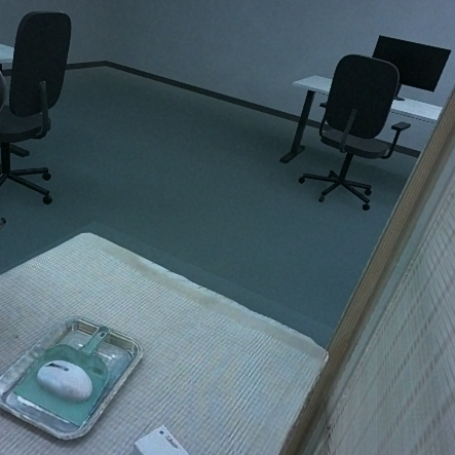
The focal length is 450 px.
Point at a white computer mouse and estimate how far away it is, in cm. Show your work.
Pixel: (58, 378)
Edges: (39, 369), (92, 391)
Span in pixels = sqrt((92 - 39)^2 + (391 - 369)^2) = 57 px
True span ≈ 10.4 cm
Distance from the camera = focal length * true span / span in pixels = 450 * 10.4 / 57 = 82.1 cm
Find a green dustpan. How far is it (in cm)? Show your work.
Pixel: (28, 382)
Edges: (45, 350), (104, 386)
Span in pixels = sqrt((104 - 45)^2 + (386 - 350)^2) = 69 px
True span ≈ 13.2 cm
Distance from the camera = focal length * true span / span in pixels = 450 * 13.2 / 69 = 86.1 cm
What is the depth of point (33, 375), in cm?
82.3
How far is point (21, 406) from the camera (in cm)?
76.7
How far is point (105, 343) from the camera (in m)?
0.924
